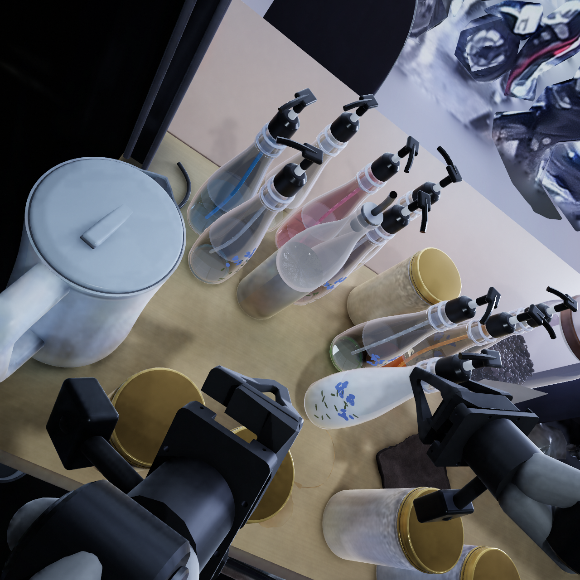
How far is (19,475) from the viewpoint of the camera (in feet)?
3.803

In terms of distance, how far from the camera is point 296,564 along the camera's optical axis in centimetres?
63.9

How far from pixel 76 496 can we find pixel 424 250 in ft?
2.014

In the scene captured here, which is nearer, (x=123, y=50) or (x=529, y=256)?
(x=123, y=50)

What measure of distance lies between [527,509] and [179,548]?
0.329 meters

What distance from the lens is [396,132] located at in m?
1.081

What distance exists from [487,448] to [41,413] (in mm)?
467

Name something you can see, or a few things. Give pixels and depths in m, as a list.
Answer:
- white kettle (91, 264): 0.390 m
- clear pump bottle (365, 348): 0.703 m
- white jar (358, 537): 0.606 m
- frosted pourer bottle (264, 292): 0.667 m
- white pump bottle (333, 403): 0.622 m

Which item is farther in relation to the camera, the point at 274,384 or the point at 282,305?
the point at 282,305

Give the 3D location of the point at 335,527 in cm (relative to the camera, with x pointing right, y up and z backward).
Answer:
(5.9, -31.2, -64.7)

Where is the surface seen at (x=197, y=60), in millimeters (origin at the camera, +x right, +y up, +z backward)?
(-101, 251, -538)

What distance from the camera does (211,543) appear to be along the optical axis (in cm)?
25.9

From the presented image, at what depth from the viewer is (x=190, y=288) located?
2.291 ft

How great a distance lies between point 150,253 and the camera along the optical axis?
1.376ft

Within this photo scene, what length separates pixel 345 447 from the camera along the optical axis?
2.420 feet

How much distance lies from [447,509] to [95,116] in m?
0.683

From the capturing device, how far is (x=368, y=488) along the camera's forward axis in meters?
0.734

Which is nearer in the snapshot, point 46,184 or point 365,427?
point 46,184
